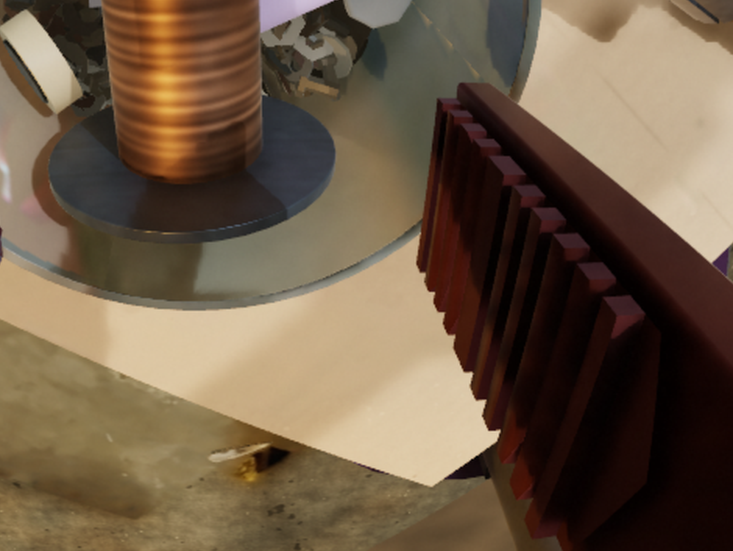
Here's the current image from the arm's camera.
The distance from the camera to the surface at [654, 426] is 42 millimeters.
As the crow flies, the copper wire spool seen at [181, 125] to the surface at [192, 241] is 20 millimeters.
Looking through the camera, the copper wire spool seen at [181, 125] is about 115 millimeters away.
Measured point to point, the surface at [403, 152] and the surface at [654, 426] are 107 millimeters apart.
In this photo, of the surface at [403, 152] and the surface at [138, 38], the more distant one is the surface at [403, 152].
